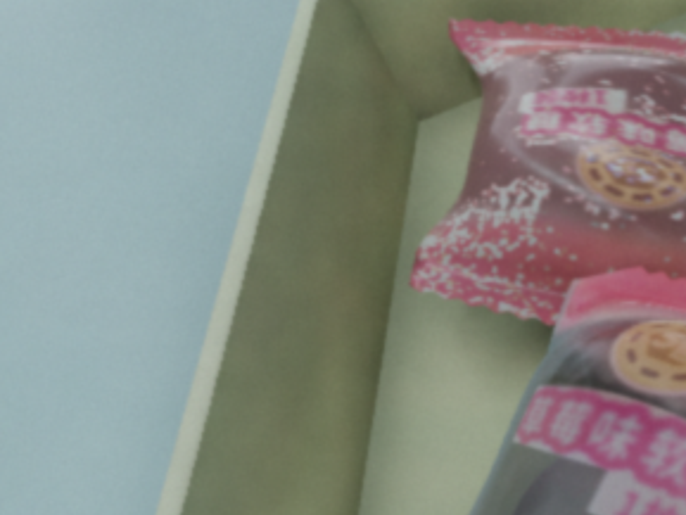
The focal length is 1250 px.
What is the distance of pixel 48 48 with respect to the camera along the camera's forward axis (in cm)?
26.0

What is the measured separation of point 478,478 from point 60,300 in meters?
0.081

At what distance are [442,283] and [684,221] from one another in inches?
1.24

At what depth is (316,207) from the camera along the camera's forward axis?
174mm

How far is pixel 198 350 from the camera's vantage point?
195 millimetres

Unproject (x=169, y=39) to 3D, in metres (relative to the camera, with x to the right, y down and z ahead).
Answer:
(-0.035, -0.045, 0.254)

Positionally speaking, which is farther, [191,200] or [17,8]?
[17,8]

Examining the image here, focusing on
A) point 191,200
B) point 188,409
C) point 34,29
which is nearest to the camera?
point 188,409

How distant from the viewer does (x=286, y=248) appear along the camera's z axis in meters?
0.164

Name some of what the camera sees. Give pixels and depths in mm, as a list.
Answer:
- pink candy packet (634, 115): 169 mm

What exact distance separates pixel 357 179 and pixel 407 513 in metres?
0.052

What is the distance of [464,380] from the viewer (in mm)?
175

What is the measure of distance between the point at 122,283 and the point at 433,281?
0.066 metres

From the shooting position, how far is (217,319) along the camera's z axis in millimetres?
149

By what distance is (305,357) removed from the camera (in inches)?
6.36

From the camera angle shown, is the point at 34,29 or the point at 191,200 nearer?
the point at 191,200

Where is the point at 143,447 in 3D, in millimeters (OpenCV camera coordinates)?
(-29, 28, 184)

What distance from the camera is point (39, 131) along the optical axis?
24.1 centimetres
